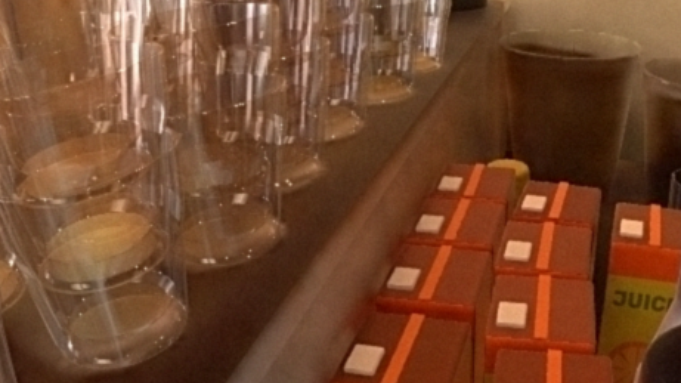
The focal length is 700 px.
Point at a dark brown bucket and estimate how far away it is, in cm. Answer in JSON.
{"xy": [556, 79], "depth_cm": 90.9}
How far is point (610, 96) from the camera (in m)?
0.92
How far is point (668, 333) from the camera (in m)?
0.27
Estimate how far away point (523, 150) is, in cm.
101.1
